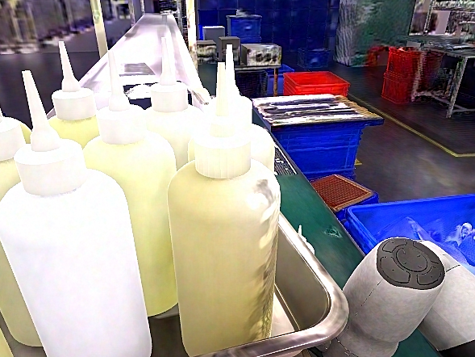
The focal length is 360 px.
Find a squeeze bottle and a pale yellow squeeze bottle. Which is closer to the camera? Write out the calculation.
Squeeze bottle: at (53, 218), depth ≈ 18.5 cm
Pale yellow squeeze bottle: at (227, 266), depth ≈ 21.6 cm
Comparison: 18.5 < 21.6
Closer: squeeze bottle
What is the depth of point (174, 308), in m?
0.328
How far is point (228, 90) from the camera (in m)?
0.272
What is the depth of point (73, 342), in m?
0.221
